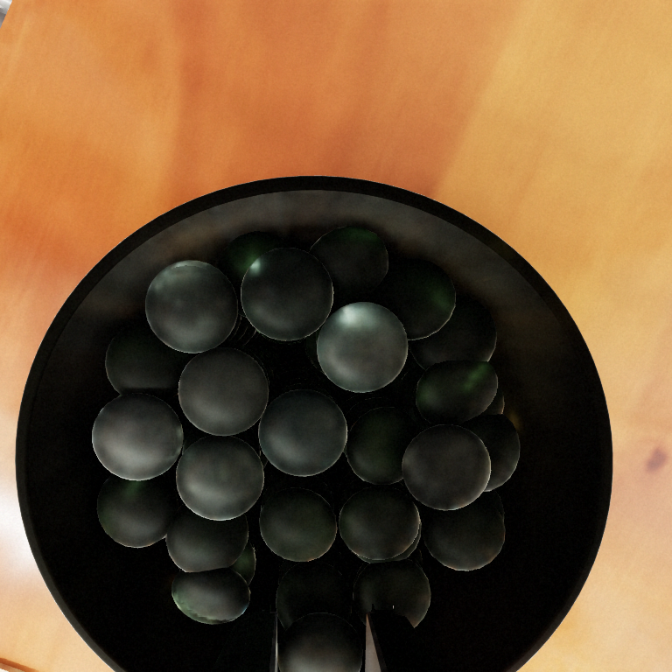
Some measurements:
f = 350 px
The estimated depth of the black go stone located at <208, 394> from the camera is 3.1 in.
The width of the black go stone located at <208, 394> is 0.8 in.
